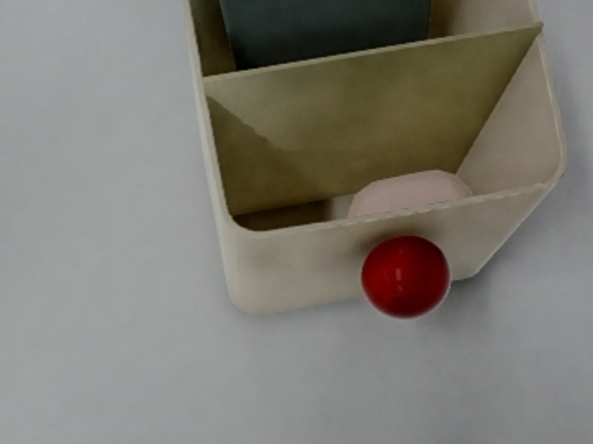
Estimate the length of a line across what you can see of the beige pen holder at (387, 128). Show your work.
Physical size ≈ 12.6 cm
Edge pixels: (203, 159), (558, 100)
Size in the image = √((558 - 203)² + (159 - 100)²) = 360 px
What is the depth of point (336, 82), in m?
0.235
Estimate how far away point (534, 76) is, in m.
0.235
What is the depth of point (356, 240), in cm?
23.5
